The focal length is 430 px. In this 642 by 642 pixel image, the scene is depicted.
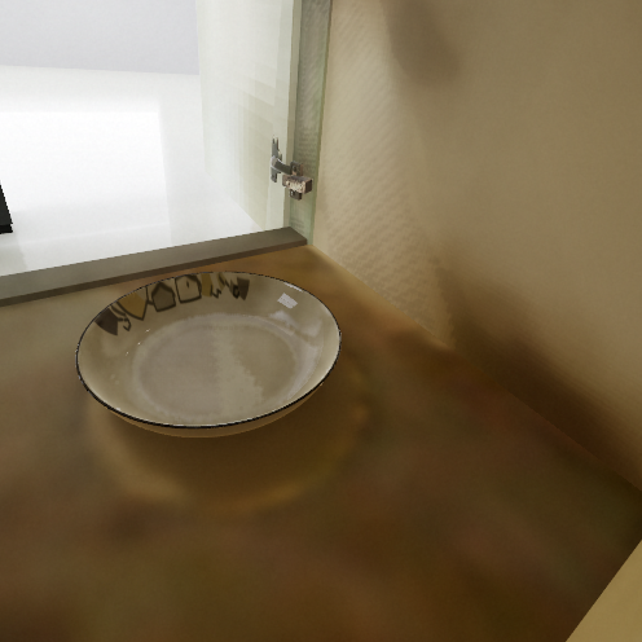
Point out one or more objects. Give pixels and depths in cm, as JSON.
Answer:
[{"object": "cabinet door", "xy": [254, 119], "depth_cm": 61.9}, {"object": "plate", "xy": [146, 350], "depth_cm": 38.1}]

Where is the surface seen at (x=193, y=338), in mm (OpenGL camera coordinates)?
(-115, -15, -400)

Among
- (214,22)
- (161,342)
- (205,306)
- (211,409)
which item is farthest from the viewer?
(214,22)

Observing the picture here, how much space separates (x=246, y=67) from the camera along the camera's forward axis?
23.75 inches

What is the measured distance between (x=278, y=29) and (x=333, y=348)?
0.399m

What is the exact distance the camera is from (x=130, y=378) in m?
0.350

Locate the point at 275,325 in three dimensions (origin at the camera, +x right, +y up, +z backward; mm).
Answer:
(-44, -4, -423)

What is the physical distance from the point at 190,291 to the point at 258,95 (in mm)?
330

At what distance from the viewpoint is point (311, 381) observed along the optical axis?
0.353 metres

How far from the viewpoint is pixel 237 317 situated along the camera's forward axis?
430 millimetres

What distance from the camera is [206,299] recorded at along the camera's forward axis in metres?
0.433

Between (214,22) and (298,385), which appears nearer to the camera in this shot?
(298,385)

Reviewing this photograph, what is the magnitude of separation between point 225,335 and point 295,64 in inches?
13.15

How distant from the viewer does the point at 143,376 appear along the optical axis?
14.03 inches

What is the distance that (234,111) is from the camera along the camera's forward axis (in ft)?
2.225

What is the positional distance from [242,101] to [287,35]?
17.6 cm

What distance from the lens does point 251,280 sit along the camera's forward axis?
1.440 ft

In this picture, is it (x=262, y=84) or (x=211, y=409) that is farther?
(x=262, y=84)
